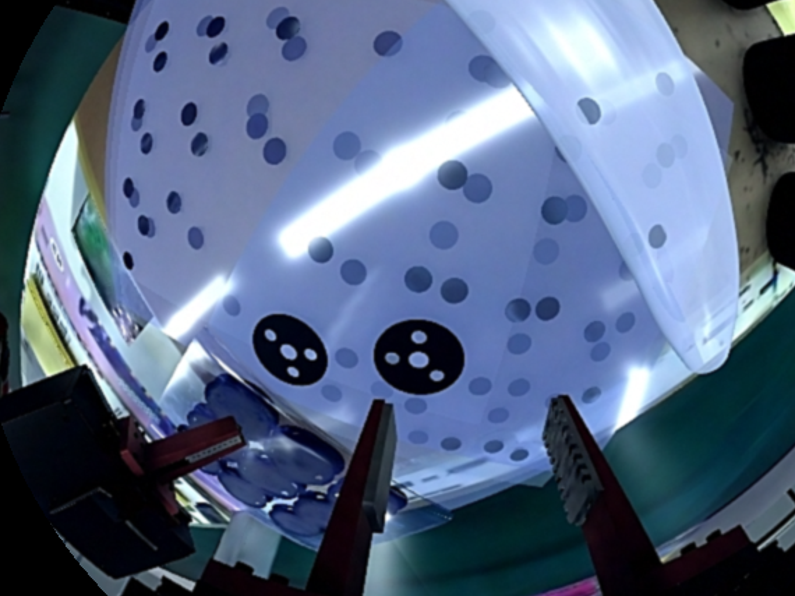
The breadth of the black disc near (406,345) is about 4.6 cm.
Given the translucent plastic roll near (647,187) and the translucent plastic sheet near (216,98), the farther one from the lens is the translucent plastic sheet.
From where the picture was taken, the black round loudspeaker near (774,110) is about 9.9 cm away.
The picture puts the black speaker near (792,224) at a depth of 11.5 cm.
